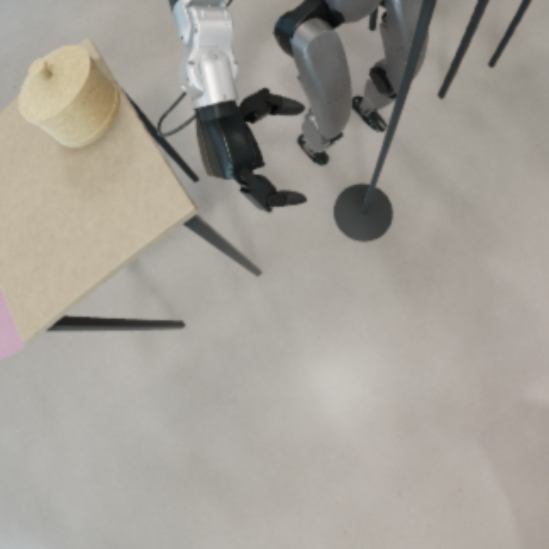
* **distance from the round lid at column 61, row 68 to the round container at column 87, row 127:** 10.0 cm.
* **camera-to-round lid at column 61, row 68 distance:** 43.9 cm.
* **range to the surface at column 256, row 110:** 40.8 cm.
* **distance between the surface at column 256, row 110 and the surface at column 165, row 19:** 144.1 cm.
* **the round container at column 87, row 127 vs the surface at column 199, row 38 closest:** The surface at column 199, row 38.
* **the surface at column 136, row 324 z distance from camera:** 88.2 cm.
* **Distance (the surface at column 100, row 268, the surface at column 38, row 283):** 12.1 cm.
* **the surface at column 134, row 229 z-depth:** 51.0 cm.
